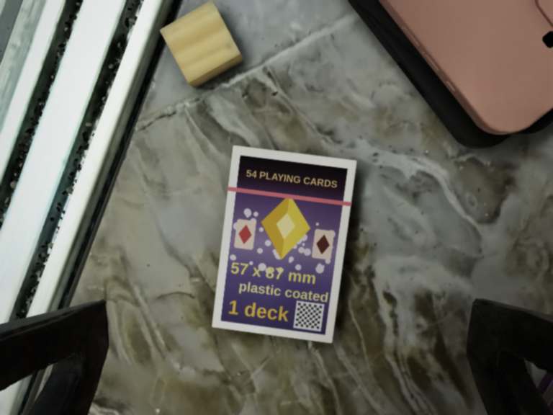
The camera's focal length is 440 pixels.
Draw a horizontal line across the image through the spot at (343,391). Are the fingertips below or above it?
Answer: above
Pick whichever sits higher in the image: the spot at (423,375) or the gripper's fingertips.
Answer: the gripper's fingertips
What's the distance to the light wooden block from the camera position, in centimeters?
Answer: 21.4
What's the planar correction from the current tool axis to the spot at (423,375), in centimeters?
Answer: right 7.6 and down 9.4
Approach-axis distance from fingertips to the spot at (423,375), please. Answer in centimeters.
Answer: 10.0
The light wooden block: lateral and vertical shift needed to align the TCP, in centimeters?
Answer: left 4.2 and up 7.7
